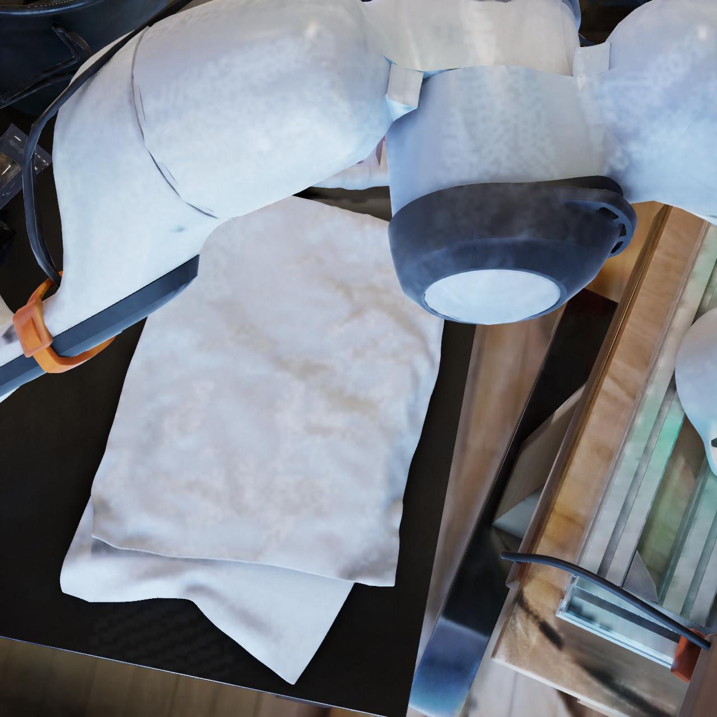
> Would you say point x=637, y=497 or point x=447, y=163 is farther from the camera? Tell me briefly.
Of point x=637, y=497 and point x=447, y=163, the one with the larger depth is point x=637, y=497.
> Would you say point x=648, y=301 or point x=475, y=691 is farther from the camera? Tell me briefly.
Of point x=648, y=301 and point x=475, y=691, the one with the larger depth is point x=475, y=691.
> Would you say point x=489, y=648 or point x=517, y=319 is farther from the camera? Tell me briefly.
Of point x=489, y=648 and point x=517, y=319, the one with the larger depth is point x=489, y=648.
> How far away does point x=353, y=281 sit from the point where this was shot? [cm] Roughly is fine. Tell me briefly.
From where the picture was taken, point x=353, y=281 is about 111 cm away.
> Now find how far point x=517, y=319 is from point x=447, y=163. [cm] Roughly is fine. Tell me briefly.
Straight-line distance, point x=447, y=163 to point x=517, y=319: 9 cm.
> From point x=475, y=691, how far is point x=637, y=497? [cm] Roughly is fine. Tell me briefly.
In the real scene, point x=475, y=691 and point x=637, y=497 are separated by 80 cm, point to point.
